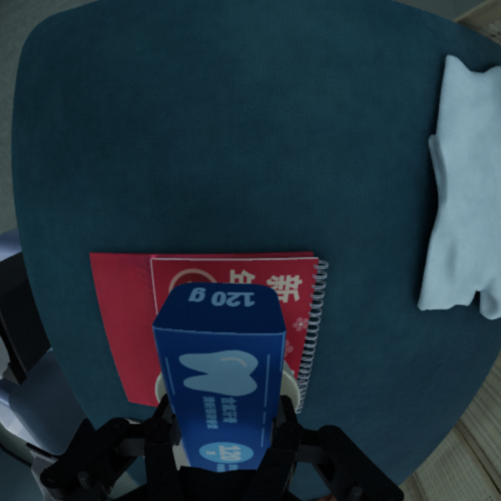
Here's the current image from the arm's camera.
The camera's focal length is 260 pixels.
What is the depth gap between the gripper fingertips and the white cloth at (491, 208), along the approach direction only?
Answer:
4 cm
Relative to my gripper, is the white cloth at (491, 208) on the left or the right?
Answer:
Right
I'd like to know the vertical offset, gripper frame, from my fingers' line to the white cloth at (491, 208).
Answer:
Up 13 cm
